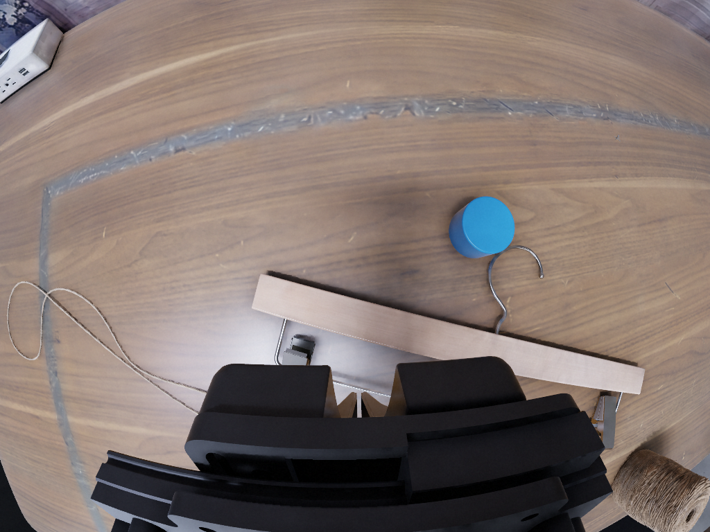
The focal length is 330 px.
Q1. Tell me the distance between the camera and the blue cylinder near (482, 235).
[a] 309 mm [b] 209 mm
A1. b

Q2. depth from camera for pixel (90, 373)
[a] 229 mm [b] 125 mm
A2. a

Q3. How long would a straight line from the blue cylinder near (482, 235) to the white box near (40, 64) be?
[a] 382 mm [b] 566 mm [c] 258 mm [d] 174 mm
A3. b

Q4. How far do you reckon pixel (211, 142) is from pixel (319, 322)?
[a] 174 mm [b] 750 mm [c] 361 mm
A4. a

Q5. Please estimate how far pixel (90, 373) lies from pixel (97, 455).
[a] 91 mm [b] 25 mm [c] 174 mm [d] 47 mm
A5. a

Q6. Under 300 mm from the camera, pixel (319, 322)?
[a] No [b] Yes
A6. b

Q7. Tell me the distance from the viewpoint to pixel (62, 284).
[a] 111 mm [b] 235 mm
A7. b

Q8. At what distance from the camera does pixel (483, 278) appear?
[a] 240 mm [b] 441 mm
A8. a

